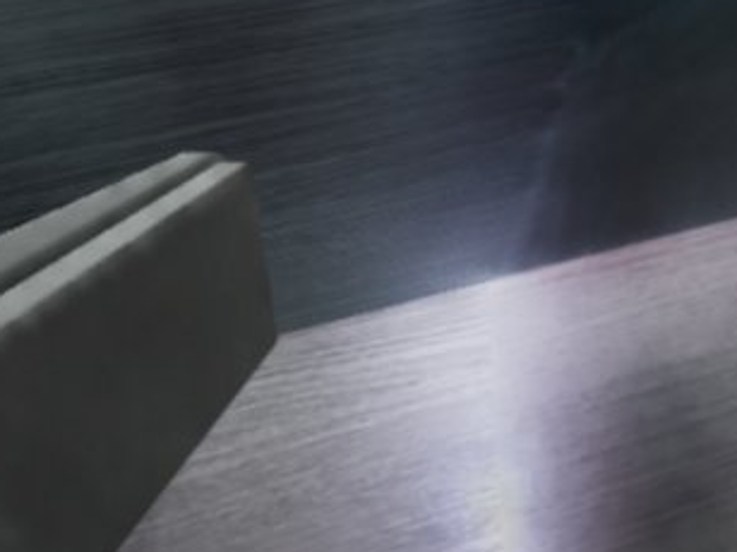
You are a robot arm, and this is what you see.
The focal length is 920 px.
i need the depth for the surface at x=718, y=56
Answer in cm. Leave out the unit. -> 42.9
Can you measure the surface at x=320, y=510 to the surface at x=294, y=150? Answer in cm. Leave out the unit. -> 19.6
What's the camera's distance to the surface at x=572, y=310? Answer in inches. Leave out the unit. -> 21.7
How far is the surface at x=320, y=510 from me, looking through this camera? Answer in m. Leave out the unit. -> 0.499
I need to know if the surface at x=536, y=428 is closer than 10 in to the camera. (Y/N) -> N
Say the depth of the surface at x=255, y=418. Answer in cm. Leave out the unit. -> 52.8
